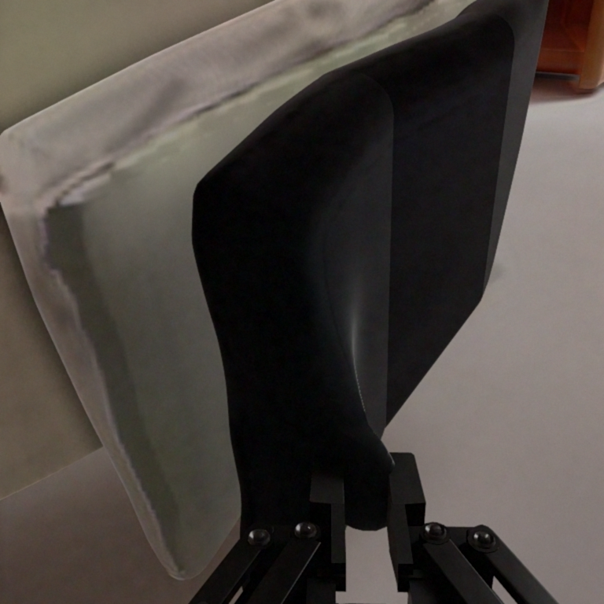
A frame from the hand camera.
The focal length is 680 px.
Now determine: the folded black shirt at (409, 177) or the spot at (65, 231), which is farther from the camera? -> folded black shirt at (409, 177)
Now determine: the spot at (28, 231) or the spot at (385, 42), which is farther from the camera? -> spot at (385, 42)
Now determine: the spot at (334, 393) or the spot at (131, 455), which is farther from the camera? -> spot at (131, 455)
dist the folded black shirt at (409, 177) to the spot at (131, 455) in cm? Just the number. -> 12.9
